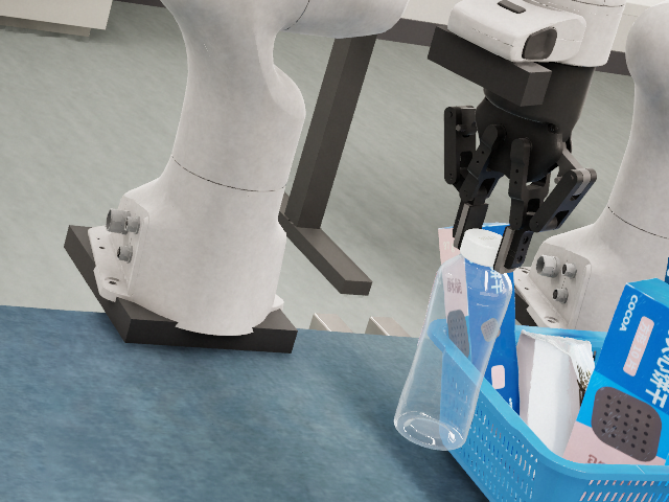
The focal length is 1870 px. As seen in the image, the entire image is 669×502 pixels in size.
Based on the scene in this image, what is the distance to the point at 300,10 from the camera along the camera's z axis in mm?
1635

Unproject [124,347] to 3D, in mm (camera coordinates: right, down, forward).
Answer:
(-190, 88, 1697)

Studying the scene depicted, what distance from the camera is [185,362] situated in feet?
5.591

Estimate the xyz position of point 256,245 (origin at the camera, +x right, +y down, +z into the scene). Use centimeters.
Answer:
(-7.2, -0.5, 172.1)

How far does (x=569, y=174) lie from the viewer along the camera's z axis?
1.349 m

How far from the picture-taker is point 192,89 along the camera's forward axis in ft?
5.504

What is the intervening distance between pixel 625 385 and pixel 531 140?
12.56 inches

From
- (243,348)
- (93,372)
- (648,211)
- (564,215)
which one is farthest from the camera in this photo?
(648,211)

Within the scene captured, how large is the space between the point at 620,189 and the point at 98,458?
699mm

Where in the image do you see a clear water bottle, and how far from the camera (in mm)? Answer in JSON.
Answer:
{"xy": [458, 313], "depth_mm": 1412}

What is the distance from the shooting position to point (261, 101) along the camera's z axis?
165.5cm

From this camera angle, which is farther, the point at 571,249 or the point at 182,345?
the point at 571,249

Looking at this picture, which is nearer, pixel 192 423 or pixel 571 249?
pixel 192 423

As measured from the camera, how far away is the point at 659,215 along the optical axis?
1.913 metres

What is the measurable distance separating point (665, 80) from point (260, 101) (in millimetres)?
417

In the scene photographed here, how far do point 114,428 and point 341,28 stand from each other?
414 mm

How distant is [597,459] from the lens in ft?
5.338

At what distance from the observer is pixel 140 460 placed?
59.51 inches
